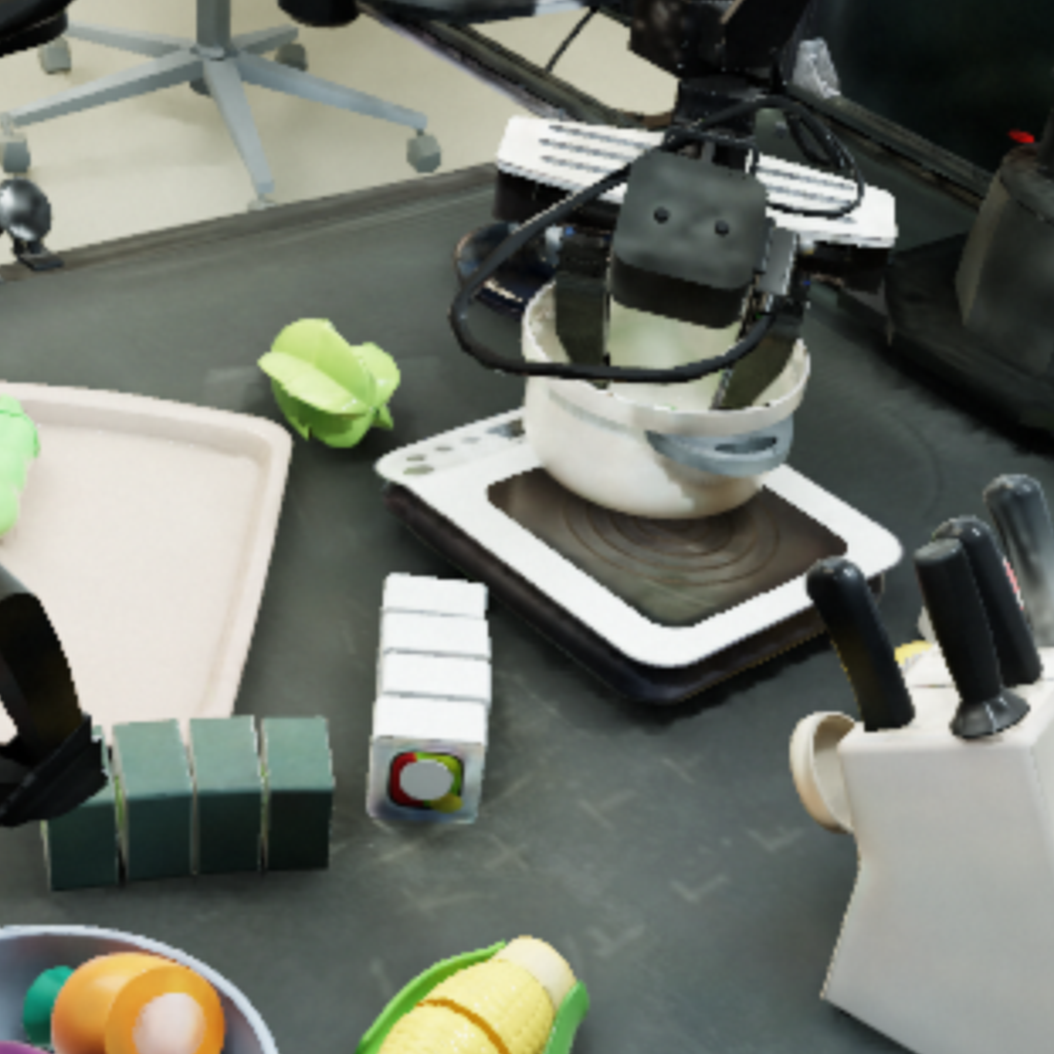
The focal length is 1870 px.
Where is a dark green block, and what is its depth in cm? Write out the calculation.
Location: (154, 774)
Edges: (148, 722), (159, 877)
Span in pixels = √((159 - 148)² + (877 - 722)²) = 155 px
Physical span ≈ 4.9 cm
Distance = focal length · physical span / span in pixels = 1870 · 4.9 / 155 = 59.1 cm
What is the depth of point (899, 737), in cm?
54.3
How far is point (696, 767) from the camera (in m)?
0.693
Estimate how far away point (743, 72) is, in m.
0.662
